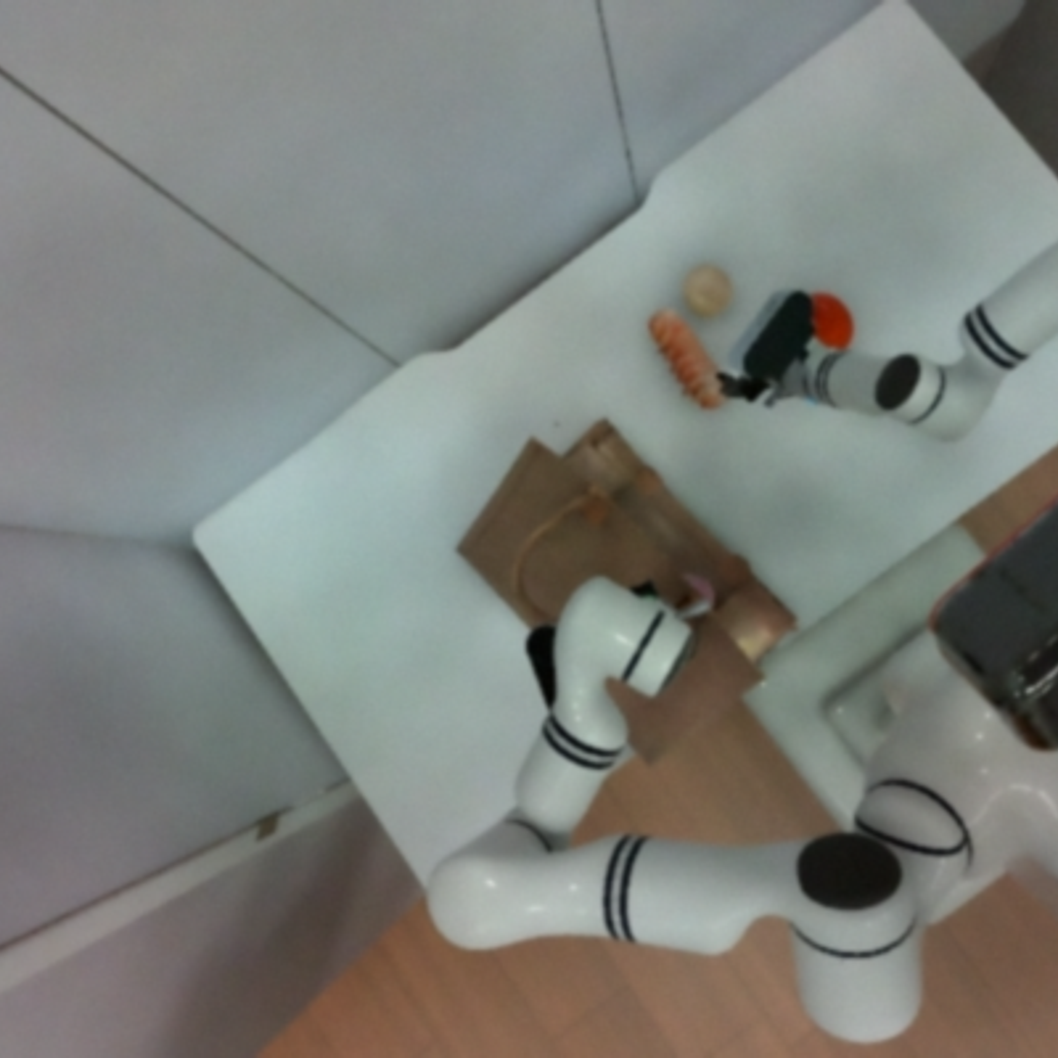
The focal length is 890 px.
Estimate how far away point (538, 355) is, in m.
1.187
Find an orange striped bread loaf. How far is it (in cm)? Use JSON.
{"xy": [704, 387], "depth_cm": 110.7}
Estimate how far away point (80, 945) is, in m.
0.694
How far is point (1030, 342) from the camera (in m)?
0.686
